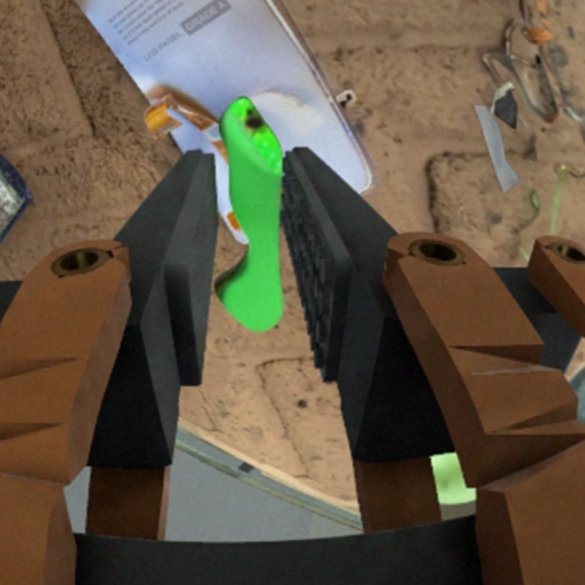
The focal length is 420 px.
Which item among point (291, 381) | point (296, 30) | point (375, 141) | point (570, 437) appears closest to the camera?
point (570, 437)

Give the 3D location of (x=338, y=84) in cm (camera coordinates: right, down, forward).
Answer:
(2.3, -9.3, 17.3)

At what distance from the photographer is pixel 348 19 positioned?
6.20 inches

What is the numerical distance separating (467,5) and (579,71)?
0.205 feet

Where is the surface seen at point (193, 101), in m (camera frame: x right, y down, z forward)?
(-0.045, -0.090, 0.179)

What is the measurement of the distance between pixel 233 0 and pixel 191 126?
0.064 m

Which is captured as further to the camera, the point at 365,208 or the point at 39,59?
the point at 39,59

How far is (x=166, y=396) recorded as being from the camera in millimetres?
47

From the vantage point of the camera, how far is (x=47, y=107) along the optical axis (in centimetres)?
19.1

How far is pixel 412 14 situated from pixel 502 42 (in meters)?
0.043

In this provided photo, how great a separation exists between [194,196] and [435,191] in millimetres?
152

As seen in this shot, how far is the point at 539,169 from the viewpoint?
0.177m

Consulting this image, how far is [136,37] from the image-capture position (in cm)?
16.1

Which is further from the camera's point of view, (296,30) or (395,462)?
(296,30)

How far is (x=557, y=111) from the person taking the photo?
0.530ft

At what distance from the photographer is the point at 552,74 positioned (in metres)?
0.154

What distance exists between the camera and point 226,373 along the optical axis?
26.7 cm
